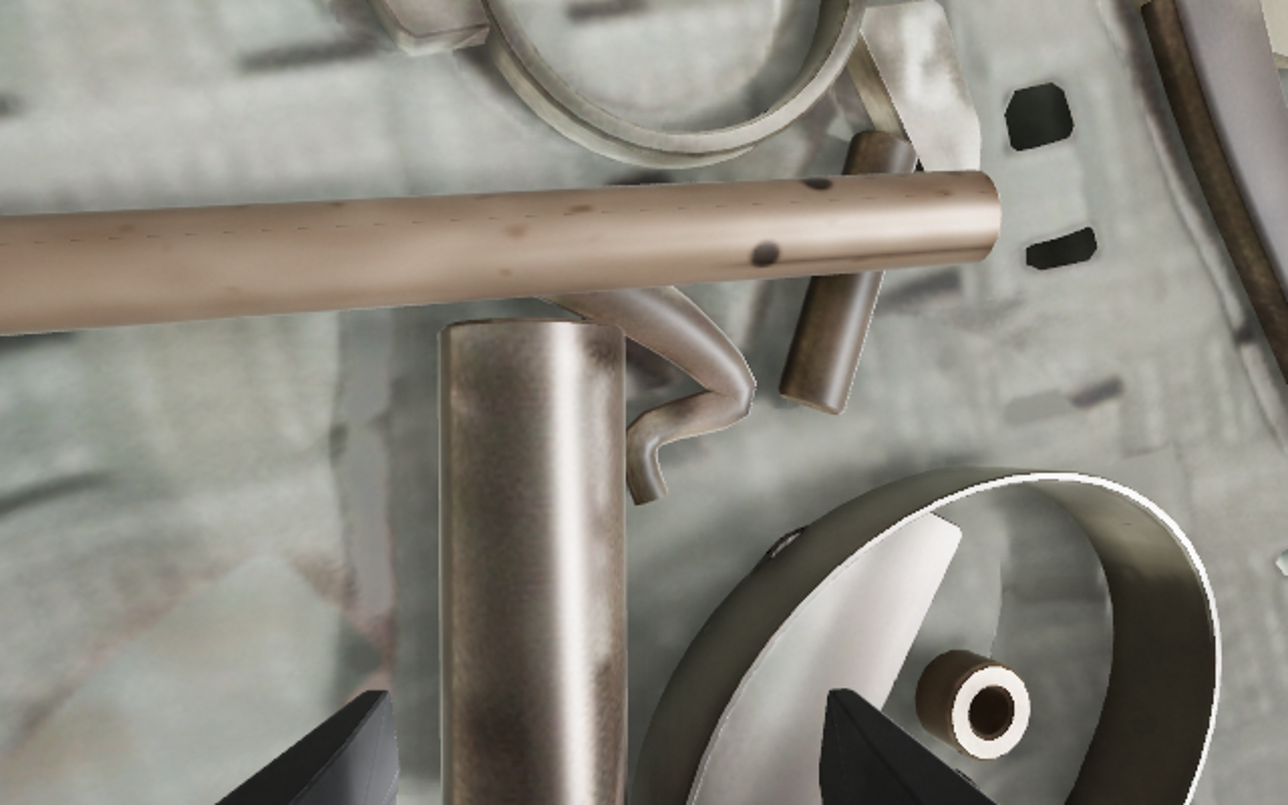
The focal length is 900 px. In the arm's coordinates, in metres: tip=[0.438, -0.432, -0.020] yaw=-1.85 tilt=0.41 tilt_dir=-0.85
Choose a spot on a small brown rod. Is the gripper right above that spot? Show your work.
Small brown rod: pixel (814, 371)
Going straight down, the gripper lands at: (540, 603)
Error right in the image ≈ 0.063 m
Error up in the image ≈ 0.043 m
Image right, in the arm's axes = (cos(yaw), sin(yaw)) = (cos(-1.85), sin(-1.85)) = (-0.276, -0.961)
Image up, in the arm's axes = (-sin(yaw), cos(yaw)) = (0.961, -0.276)
Move = error right · image right + error up · image up = 0.063 · (-0.276, -0.961) + 0.043 · (0.961, -0.276) = (0.024, -0.072) m
New position = tip + move = (0.438, -0.432) + (0.024, -0.072) = (0.462, -0.504) m
Length of the move = √(0.024² + (-0.072)²) = 0.076 m
Lined up (within 0.02 m)? 0.076 ≥ 0.02, so no
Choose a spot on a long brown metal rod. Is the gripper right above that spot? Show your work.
Long brown metal rod: pixel (542, 236)
Going straight down, the gripper lands at: (540, 603)
Error right in the image ≈ 0.001 m
Error up in the image ≈ 0.067 m
Image right, in the arm's axes = (cos(yaw), sin(yaw)) = (cos(-1.85), sin(-1.85)) = (-0.276, -0.961)
Image up, in the arm's axes = (-sin(yaw), cos(yaw)) = (0.961, -0.276)
Move = error right · image right + error up · image up = 0.001 · (-0.276, -0.961) + 0.067 · (0.961, -0.276) = (0.064, -0.019) m
New position = tip + move = (0.438, -0.432) + (0.064, -0.019) = (0.502, -0.451) m
Length of the move = √(0.064² + (-0.019)²) = 0.067 m
Lined up (within 0.02 m)? 0.067 ≥ 0.02, so no
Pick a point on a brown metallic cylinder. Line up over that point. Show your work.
Brown metallic cylinder: pixel (498, 576)
Going straight down, the gripper lands at: (540, 603)
Error right in the image ≈ -0.007 m
Error up in the image ≈ 0.004 m
Image right, in the arm's axes = (cos(yaw), sin(yaw)) = (cos(-1.85), sin(-1.85)) = (-0.276, -0.961)
Image up, in the arm's axes = (-sin(yaw), cos(yaw)) = (0.961, -0.276)
Move = error right · image right + error up · image up = -0.007 · (-0.276, -0.961) + 0.004 · (0.961, -0.276) = (0.006, 0.006) m
New position = tip + move = (0.438, -0.432) + (0.006, 0.006) = (0.444, -0.426) m
Length of the move = √(0.006² + 0.006²) = 0.008 m
Lined up already (within 0.02 m)? 0.008 < 0.02, so yes
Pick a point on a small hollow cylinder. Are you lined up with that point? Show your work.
Small hollow cylinder: pixel (967, 707)
Going straight down, the gripper lands at: (540, 603)
Error right in the image ≈ 0.101 m
Error up in the image ≈ -0.033 m
Image right, in the arm's axes = (cos(yaw), sin(yaw)) = (cos(-1.85), sin(-1.85)) = (-0.276, -0.961)
Image up, in the arm's axes = (-sin(yaw), cos(yaw)) = (0.961, -0.276)
Move = error right · image right + error up · image up = 0.101 · (-0.276, -0.961) + (-0.033) · (0.961, -0.276) = (-0.060, -0.088) m
New position = tip + move = (0.438, -0.432) + (-0.060, -0.088) = (0.378, -0.520) m
Length of the move = √((-0.060)² + (-0.088)²) = 0.107 m
Lined up (within 0.02 m)? 0.107 ≥ 0.02, so no
